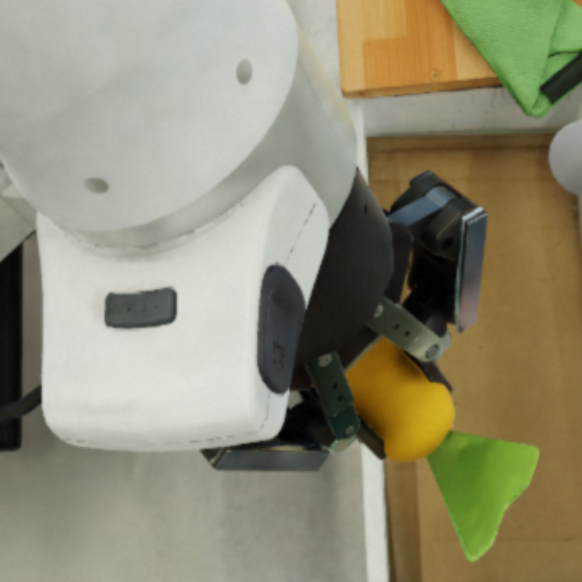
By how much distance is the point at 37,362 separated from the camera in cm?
124.7

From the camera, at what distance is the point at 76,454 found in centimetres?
120.8

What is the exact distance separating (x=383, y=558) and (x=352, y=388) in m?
0.20

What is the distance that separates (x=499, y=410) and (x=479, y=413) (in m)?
0.01

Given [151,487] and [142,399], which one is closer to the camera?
[142,399]

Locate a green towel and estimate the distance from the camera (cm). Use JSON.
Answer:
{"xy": [512, 13], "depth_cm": 65.9}

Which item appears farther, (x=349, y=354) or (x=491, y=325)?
(x=491, y=325)

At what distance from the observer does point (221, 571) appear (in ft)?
3.77

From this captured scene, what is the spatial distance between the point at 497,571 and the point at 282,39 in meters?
0.49

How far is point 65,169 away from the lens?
0.23m

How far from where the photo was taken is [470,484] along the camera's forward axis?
411 millimetres

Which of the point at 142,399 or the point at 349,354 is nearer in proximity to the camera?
the point at 142,399

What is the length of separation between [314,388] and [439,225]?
3.02 inches

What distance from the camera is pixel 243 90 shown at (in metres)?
0.24

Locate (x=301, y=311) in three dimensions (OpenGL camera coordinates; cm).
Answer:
(0.3, -0.5, -26.4)

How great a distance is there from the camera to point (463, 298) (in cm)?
39.4

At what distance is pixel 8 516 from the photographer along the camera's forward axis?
1.20 meters

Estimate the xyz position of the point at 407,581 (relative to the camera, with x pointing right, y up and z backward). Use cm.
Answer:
(7.5, -18.8, -65.3)
